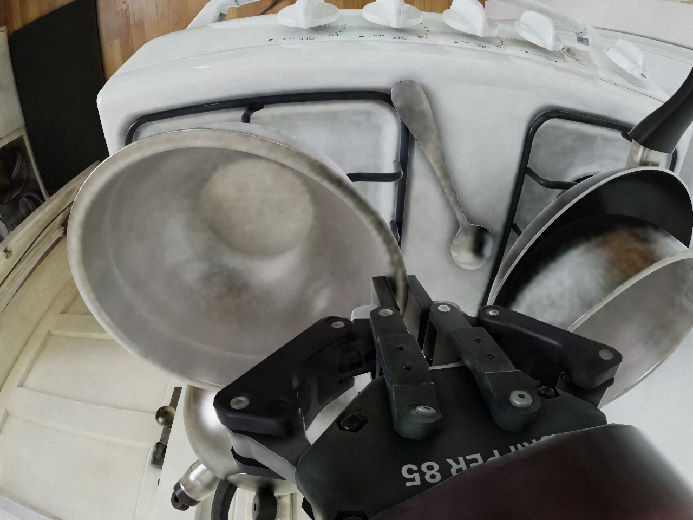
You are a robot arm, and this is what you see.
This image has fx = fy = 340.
Is the separation between the stove grate at (196, 109) and the camera under 480 millimetres?

yes

Is the separation between the silver spoon at (468, 239) and the camera under 100 millimetres?

no

Is the separation between the spot at pixel (490, 155) and the camera under 320 millimetres?

yes

Is the separation between the knob at (633, 63) and the camera under 110 millimetres?

no

